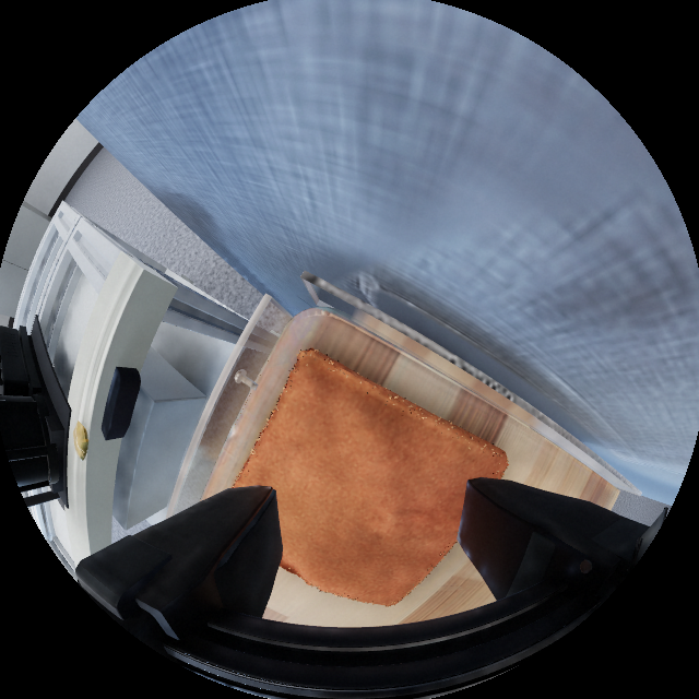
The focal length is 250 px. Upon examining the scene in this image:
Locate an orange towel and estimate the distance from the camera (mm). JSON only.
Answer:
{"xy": [399, 474], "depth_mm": 85}

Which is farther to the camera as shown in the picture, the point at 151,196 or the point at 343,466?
the point at 151,196

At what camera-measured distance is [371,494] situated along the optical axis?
3.30 inches

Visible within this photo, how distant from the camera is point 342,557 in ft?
0.26

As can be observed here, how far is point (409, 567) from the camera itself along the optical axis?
0.08 m

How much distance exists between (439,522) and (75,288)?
0.42 meters

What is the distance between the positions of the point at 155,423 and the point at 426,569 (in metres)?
0.42

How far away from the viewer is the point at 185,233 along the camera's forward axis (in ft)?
2.34

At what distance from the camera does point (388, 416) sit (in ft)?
0.29

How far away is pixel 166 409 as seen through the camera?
32.3 centimetres

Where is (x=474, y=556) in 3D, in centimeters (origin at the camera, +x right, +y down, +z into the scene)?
(3.2, 5.3, 4.2)

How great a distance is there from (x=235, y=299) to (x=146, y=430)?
47.1cm

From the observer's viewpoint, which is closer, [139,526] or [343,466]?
[343,466]

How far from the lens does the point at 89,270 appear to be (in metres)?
0.12

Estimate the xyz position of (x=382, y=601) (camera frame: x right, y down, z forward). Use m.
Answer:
(0.016, 0.123, 0.075)

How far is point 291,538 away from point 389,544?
0.136 ft

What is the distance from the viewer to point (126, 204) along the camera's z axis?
781mm

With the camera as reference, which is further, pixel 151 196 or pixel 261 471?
pixel 151 196
